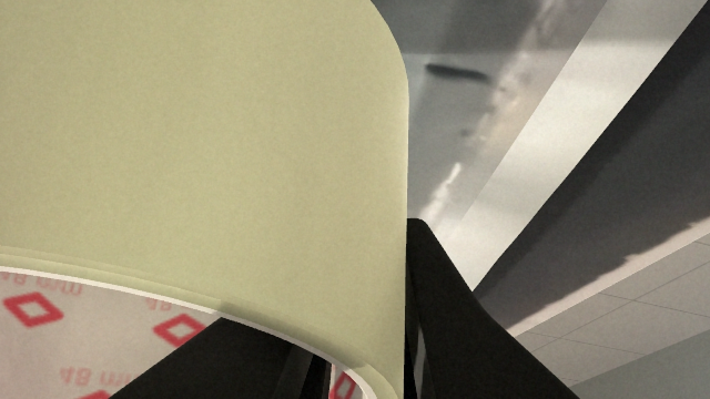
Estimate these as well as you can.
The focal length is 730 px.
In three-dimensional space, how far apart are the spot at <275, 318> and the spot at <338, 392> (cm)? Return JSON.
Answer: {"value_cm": 4.8}
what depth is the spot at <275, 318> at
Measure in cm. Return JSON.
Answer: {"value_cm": 6.6}
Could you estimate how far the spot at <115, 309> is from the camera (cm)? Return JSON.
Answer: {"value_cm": 13.7}
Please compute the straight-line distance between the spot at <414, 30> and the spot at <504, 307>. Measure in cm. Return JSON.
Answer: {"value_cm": 28.2}
